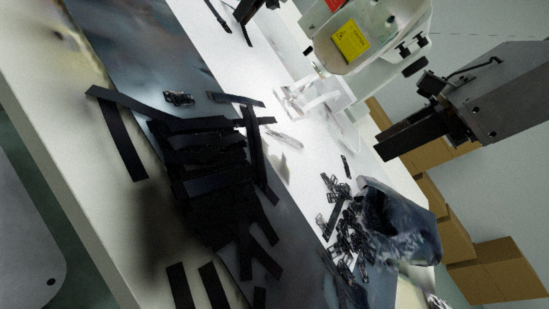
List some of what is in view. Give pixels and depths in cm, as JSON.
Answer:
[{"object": "sewing machine", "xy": [400, 31], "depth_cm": 38.5}, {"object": "black strap", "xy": [111, 121], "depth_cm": 25.9}]

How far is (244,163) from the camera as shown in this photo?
344 mm

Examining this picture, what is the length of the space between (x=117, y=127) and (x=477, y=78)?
14.96 inches

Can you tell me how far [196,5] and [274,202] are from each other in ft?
1.429

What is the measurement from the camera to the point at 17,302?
1.391ft

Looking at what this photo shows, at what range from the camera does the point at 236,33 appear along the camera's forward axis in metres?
0.560

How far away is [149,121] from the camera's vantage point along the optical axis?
280 millimetres

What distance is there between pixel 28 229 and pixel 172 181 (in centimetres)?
45.7

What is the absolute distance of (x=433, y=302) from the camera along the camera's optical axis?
61.4 centimetres

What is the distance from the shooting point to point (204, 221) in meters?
0.256

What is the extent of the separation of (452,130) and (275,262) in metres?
0.252

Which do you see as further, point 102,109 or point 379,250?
point 379,250

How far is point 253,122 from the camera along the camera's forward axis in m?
0.418

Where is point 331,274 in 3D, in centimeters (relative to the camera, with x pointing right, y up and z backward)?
(8.9, -18.7, -37.5)

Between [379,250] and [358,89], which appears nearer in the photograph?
[379,250]

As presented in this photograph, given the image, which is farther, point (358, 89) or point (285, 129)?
point (358, 89)

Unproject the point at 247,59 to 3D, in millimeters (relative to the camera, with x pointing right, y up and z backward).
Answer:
(-60, 212, -536)

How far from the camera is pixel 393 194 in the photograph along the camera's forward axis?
59.7 cm
